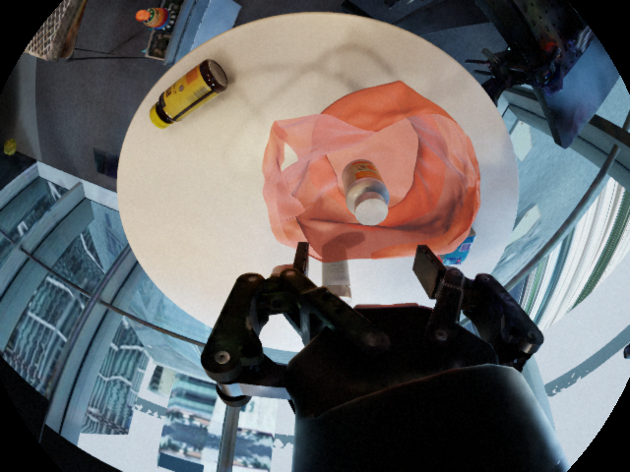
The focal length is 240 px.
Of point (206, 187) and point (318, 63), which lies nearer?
point (318, 63)

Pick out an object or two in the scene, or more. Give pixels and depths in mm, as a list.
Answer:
- plastic bag [384, 117]: 187 mm
- small bottle [361, 173]: 285 mm

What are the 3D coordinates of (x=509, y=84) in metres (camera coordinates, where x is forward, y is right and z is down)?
(0.250, 0.333, -0.261)

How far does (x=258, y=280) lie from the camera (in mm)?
110

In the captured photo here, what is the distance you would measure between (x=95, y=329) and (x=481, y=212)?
1890mm

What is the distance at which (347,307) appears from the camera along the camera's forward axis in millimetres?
86

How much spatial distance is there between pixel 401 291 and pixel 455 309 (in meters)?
0.482

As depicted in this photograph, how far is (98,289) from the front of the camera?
1007 mm

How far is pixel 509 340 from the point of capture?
70 mm

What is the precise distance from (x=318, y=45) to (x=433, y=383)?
318mm

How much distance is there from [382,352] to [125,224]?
1.828 feet

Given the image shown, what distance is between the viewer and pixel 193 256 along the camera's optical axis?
0.462m

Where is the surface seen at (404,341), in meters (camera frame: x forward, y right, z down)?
(0.078, 0.033, 0.039)

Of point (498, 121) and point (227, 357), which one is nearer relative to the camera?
point (227, 357)

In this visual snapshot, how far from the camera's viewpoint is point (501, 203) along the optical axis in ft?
1.176

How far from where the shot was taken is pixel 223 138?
0.302 m

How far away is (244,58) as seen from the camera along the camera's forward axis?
23.0 cm

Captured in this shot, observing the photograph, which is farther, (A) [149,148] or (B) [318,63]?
(A) [149,148]
